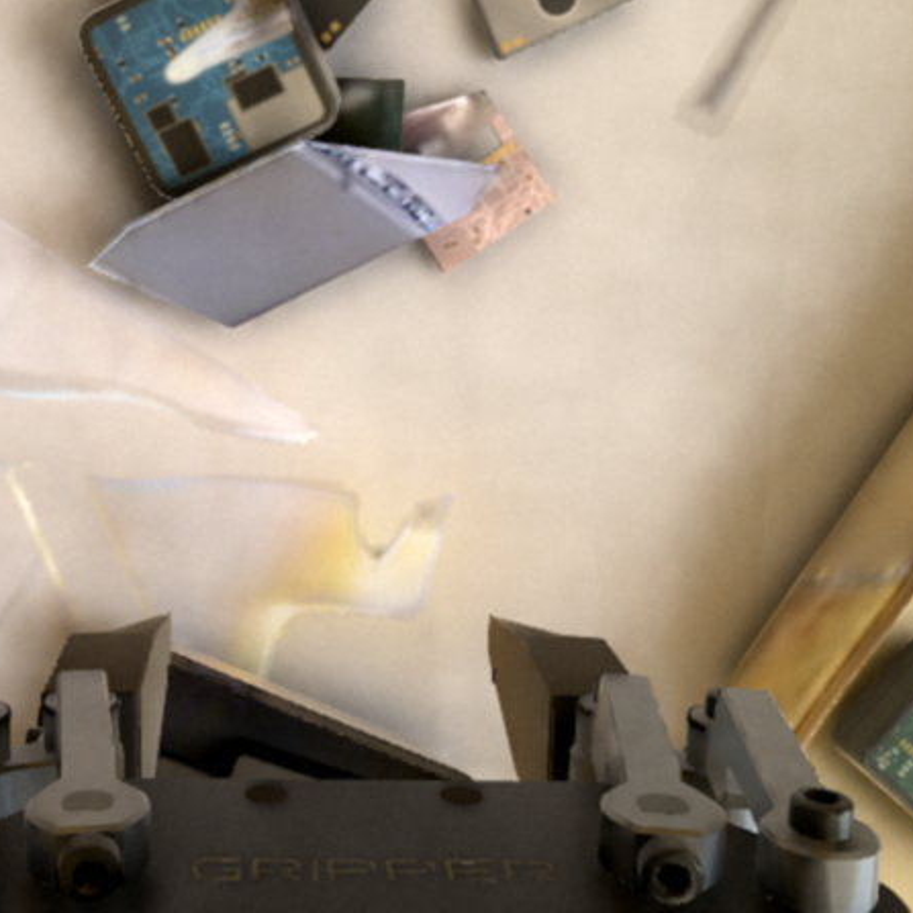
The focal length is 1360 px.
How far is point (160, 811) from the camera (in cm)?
13.5
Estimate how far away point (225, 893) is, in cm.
11.9
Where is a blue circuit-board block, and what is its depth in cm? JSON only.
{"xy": [213, 39], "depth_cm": 25.6}
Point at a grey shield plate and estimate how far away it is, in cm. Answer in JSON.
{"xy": [354, 195], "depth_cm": 27.1}
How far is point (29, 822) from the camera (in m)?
0.120
